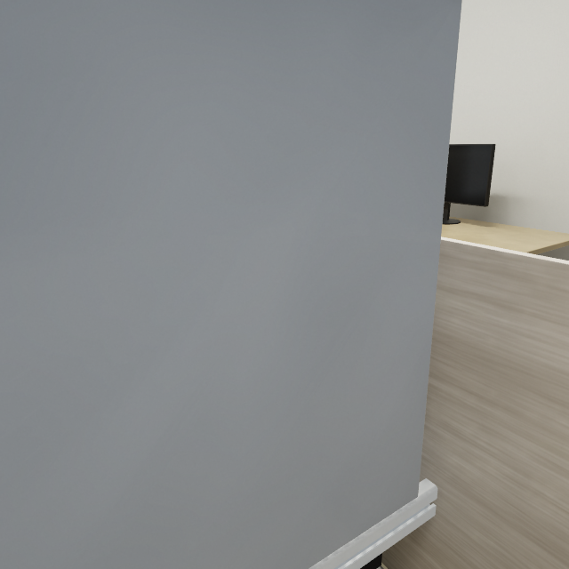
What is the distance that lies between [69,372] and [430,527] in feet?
1.42

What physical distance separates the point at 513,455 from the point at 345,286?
0.725 ft

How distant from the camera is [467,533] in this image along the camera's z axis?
1.454 feet

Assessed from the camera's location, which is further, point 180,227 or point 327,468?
point 327,468

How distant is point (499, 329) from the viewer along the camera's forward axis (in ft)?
1.22

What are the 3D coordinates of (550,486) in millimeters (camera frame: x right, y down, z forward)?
(214, 163, 361)

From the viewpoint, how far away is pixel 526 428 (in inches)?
14.52

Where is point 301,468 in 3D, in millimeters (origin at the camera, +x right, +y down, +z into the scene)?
(13, 138, 338)

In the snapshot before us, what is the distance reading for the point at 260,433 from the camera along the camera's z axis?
306mm

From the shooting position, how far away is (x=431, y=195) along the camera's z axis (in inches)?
13.63

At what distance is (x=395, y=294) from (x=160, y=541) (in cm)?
23.5

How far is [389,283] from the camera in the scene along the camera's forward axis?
1.127 feet

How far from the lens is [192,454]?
27.8 cm

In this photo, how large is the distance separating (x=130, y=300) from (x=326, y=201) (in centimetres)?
13.6

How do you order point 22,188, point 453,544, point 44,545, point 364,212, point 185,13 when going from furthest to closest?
point 453,544 → point 364,212 → point 44,545 → point 185,13 → point 22,188

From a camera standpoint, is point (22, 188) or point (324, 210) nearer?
point (22, 188)

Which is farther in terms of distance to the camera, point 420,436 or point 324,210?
point 420,436

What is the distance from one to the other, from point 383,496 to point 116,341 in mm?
300

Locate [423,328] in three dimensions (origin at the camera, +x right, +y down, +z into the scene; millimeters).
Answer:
(119, 38, 382)

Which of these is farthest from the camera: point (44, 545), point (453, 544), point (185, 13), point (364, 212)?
point (453, 544)

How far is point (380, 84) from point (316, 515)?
12.83 inches

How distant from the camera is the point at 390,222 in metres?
0.33

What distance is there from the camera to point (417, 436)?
41.8 centimetres
